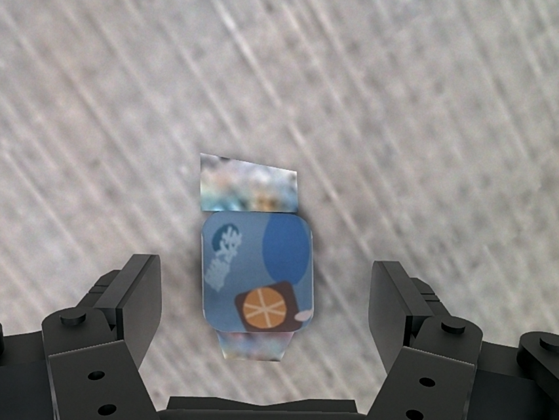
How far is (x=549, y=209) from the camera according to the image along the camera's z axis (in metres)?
0.166

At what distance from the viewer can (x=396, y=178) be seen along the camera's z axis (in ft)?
0.534

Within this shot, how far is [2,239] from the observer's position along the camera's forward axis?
0.547 feet

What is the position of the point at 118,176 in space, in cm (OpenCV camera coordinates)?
(-5.0, -1.1, 16.2)

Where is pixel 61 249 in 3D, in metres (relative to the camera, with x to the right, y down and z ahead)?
(-0.071, 0.013, 0.168)

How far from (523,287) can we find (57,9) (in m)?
0.171

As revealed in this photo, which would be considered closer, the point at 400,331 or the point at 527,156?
the point at 400,331

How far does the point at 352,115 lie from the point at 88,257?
3.81 inches

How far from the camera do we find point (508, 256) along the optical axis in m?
0.170

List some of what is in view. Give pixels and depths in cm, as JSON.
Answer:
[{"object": "small blue packet", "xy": [257, 323], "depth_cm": 16.7}]

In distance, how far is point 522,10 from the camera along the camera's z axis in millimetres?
150

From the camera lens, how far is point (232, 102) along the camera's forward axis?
156 mm

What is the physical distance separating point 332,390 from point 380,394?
11.3 cm

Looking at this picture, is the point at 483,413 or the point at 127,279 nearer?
the point at 483,413

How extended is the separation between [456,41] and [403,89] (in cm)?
2.1

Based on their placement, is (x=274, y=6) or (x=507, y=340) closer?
(x=274, y=6)

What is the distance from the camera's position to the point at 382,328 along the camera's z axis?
5.38 inches

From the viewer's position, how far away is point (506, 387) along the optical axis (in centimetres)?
10.1
